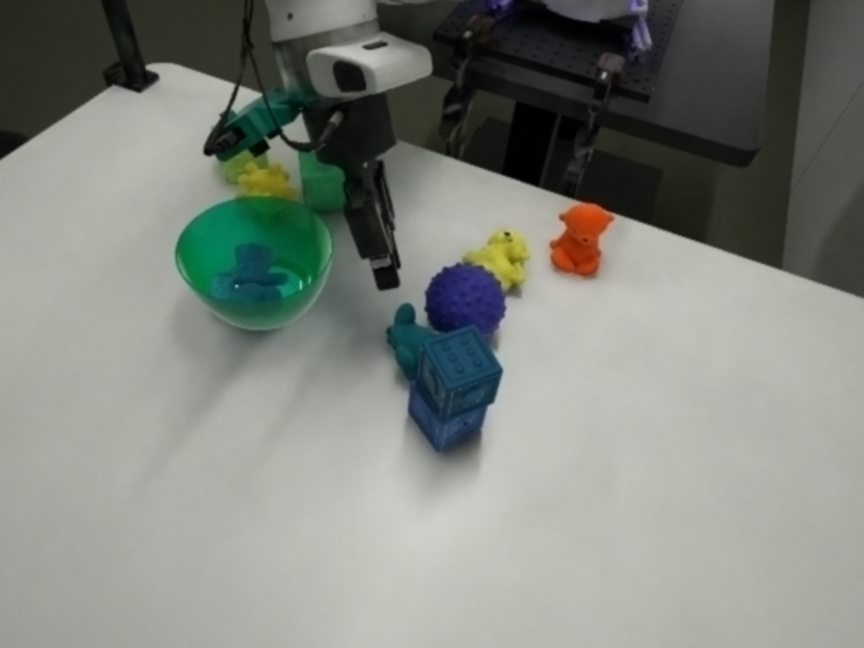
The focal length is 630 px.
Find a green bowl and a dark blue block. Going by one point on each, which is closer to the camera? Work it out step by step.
Green bowl: pixel (308, 263), depth: about 70.1 cm
Dark blue block: pixel (453, 386), depth: about 51.8 cm
Comparison: 51.8 < 70.1
Answer: dark blue block
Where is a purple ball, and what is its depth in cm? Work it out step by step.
Position in the image: (449, 303)
Edges: (426, 294), (505, 302)
Size in the image = sqrt((505 - 426)^2 + (302 - 294)^2) = 79 px
True size: about 8.1 cm
Distance = focal length * true size / size in the image = 630 * 8.1 / 79 = 64.6 cm
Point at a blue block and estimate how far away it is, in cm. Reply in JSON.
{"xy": [462, 423], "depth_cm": 58.0}
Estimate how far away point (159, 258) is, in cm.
71.4
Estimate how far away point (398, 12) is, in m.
0.917
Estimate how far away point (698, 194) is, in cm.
192.5
